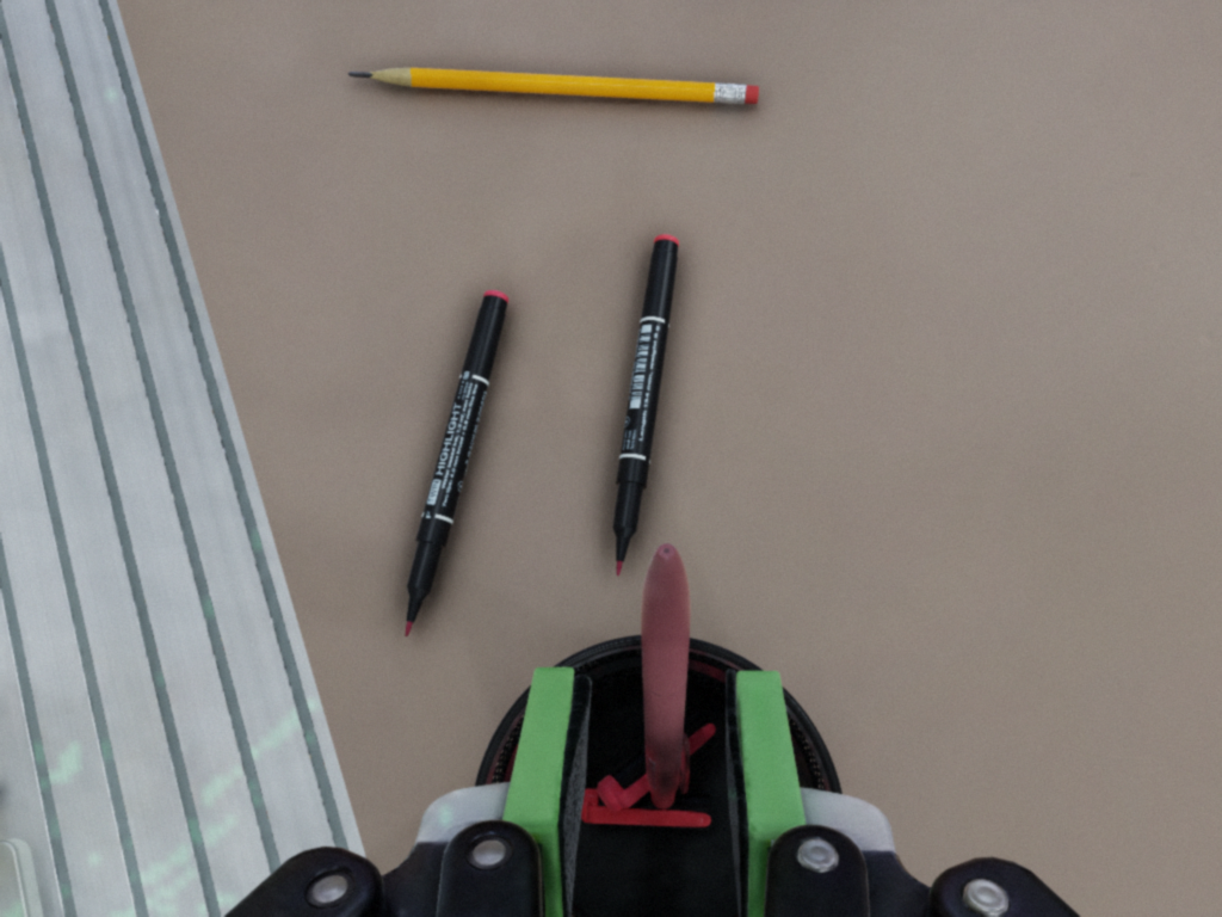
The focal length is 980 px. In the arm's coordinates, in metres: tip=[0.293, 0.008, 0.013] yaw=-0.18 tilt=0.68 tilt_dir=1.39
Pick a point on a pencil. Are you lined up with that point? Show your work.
Pencil: at (672, 91)
Spot straight below the gripper: (659, 732)
Error right in the image ≈ 0.006 m
Error up in the image ≈ 0.240 m
Image right, in the arm's axes = (cos(yaw), sin(yaw)) = (cos(-0.18), sin(-0.18)) = (0.984, -0.179)
Image up, in the arm's axes = (-sin(yaw), cos(yaw)) = (0.179, 0.984)
Move = error right * image right + error up * image up = 0.006 * (0.984, -0.179) + 0.240 * (0.179, 0.984) = (0.049, 0.235) m
Goal = tip + move = (0.293, 0.008) + (0.049, 0.235) = (0.342, 0.243) m
Length of the move = sqrt(0.049^2 + 0.235^2) = 0.240 m
Lined up (within 0.02 m)? 0.240 >= 0.02, so no
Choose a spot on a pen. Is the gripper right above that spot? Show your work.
Pen: at (666, 711)
Spot straight below the gripper: (659, 732)
Error right in the image ≈ 0.002 m
Error up in the image ≈ 0.005 m
Image right, in the arm's axes = (cos(yaw), sin(yaw)) = (cos(-0.18), sin(-0.18)) = (0.984, -0.179)
Image up, in the arm's axes = (-sin(yaw), cos(yaw)) = (0.179, 0.984)
Move = error right * image right + error up * image up = 0.002 * (0.984, -0.179) + 0.005 * (0.179, 0.984) = (0.003, 0.005) m
Goal = tip + move = (0.293, 0.008) + (0.003, 0.005) = (0.296, 0.013) m
Length of the move = sqrt(0.003^2 + 0.005^2) = 0.006 m
Lined up (within 0.02 m)? 0.006 < 0.02, so yes
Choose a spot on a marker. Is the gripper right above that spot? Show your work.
Marker: at (648, 333)
Spot straight below the gripper: (659, 732)
Error right in the image ≈ -0.004 m
Error up in the image ≈ 0.137 m
Image right, in the arm's axes = (cos(yaw), sin(yaw)) = (cos(-0.18), sin(-0.18)) = (0.984, -0.179)
Image up, in the arm's axes = (-sin(yaw), cos(yaw)) = (0.179, 0.984)
Move = error right * image right + error up * image up = -0.004 * (0.984, -0.179) + 0.137 * (0.179, 0.984) = (0.021, 0.136) m
Goal = tip + move = (0.293, 0.008) + (0.021, 0.136) = (0.314, 0.144) m
Length of the move = sqrt(0.021^2 + 0.136^2) = 0.138 m
Lined up (within 0.02 m)? 0.138 >= 0.02, so no
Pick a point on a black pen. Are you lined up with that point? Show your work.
Black pen: at (443, 477)
Spot straight below the gripper: (659, 732)
Error right in the image ≈ -0.072 m
Error up in the image ≈ 0.084 m
Image right, in the arm's axes = (cos(yaw), sin(yaw)) = (cos(-0.18), sin(-0.18)) = (0.984, -0.179)
Image up, in the arm's axes = (-sin(yaw), cos(yaw)) = (0.179, 0.984)
Move = error right * image right + error up * image up = -0.072 * (0.984, -0.179) + 0.084 * (0.179, 0.984) = (-0.056, 0.096) m
Goal = tip + move = (0.293, 0.008) + (-0.056, 0.096) = (0.237, 0.104) m
Length of the move = sqrt((-0.056)^2 + 0.096^2) = 0.111 m
Lined up (within 0.02 m)? 0.111 >= 0.02, so no
